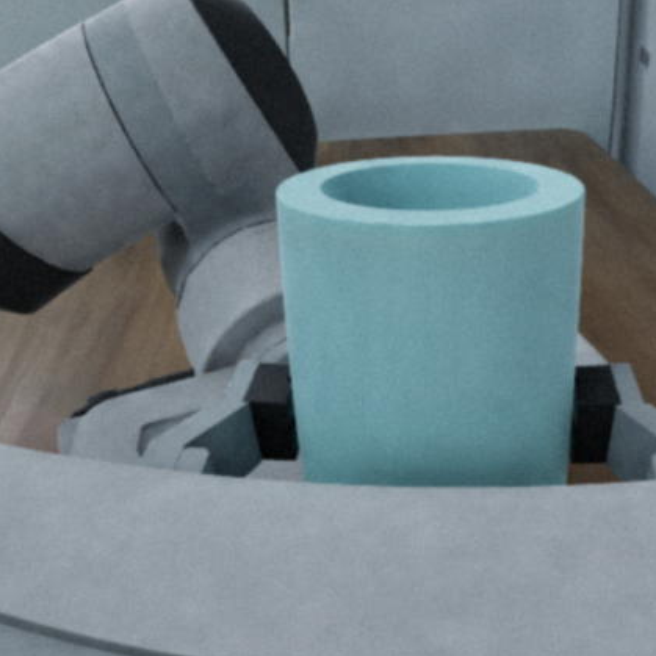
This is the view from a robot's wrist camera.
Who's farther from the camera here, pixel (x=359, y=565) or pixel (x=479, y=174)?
pixel (x=479, y=174)

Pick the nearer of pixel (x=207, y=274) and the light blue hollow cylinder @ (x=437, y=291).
the light blue hollow cylinder @ (x=437, y=291)

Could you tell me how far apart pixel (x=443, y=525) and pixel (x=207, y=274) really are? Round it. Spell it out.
seven inches

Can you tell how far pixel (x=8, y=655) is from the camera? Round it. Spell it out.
four inches

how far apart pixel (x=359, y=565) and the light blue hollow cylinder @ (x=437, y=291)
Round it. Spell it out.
two inches

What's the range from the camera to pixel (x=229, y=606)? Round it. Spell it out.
four inches

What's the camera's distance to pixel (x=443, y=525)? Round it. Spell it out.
four inches

